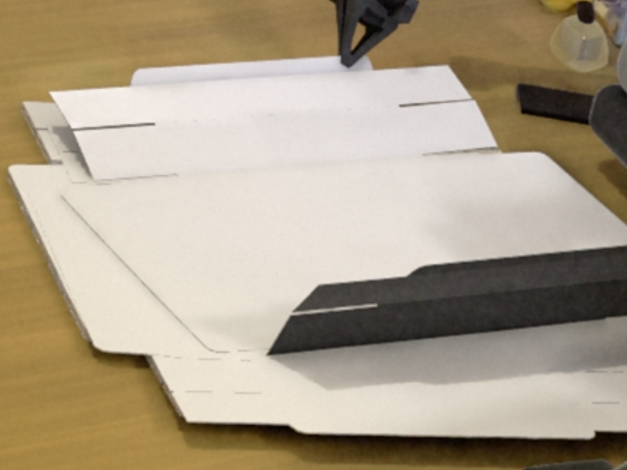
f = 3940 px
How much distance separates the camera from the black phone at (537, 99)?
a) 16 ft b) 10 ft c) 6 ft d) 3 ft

a

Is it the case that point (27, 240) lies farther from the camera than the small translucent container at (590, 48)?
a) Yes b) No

b

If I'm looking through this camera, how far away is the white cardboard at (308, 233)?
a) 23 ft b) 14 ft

b

